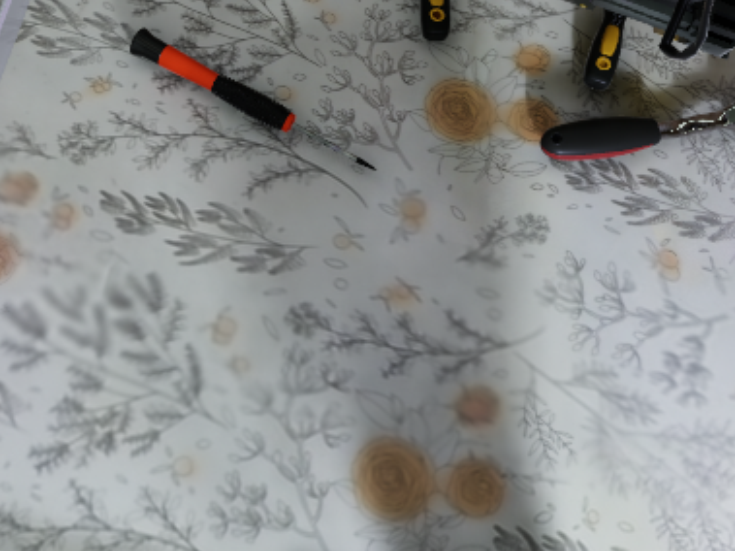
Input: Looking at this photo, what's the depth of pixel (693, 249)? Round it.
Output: 54 centimeters
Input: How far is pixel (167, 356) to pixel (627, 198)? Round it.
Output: 26 centimeters
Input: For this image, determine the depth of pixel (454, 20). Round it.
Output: 57 centimeters
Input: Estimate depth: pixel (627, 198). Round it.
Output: 55 centimeters
